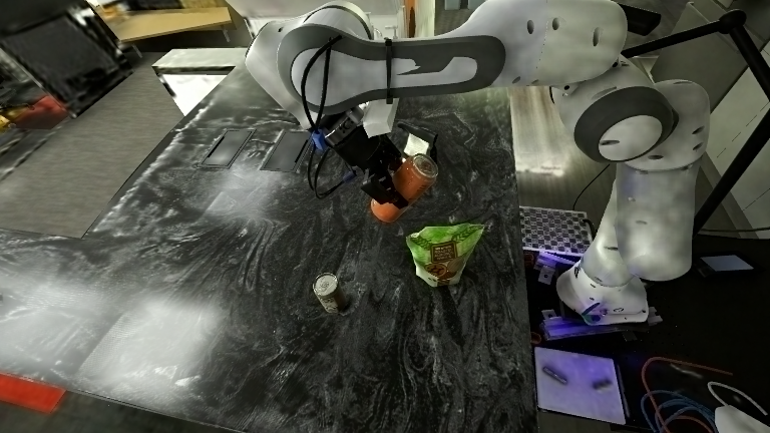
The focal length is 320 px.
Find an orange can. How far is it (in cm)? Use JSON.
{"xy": [417, 179], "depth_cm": 56.1}
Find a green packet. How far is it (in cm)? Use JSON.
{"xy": [451, 255], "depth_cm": 71.5}
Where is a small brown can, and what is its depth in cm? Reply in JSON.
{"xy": [327, 286], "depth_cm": 70.7}
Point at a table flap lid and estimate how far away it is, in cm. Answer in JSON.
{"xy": [225, 152], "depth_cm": 120.0}
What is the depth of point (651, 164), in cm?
49.8
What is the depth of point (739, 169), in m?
0.794
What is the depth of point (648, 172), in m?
0.511
